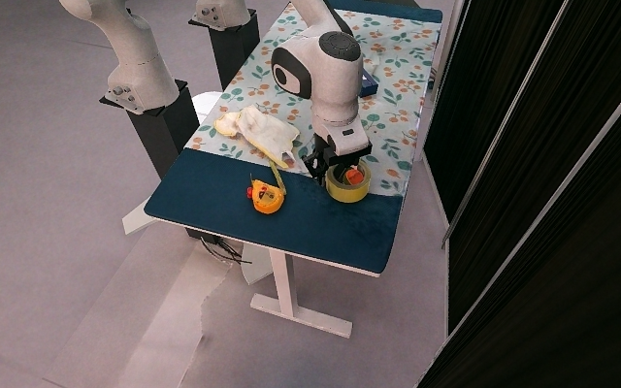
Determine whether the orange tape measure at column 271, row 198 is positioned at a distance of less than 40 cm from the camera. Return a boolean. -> false
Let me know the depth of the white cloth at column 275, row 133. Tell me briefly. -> 101.3 cm from the camera.
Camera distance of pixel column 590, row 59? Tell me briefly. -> Close to 68.1 cm.
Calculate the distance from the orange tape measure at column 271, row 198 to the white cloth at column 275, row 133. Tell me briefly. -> About 23.4 cm.
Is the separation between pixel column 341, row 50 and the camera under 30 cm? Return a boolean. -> false
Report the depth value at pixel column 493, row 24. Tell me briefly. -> Roughly 118.9 cm.
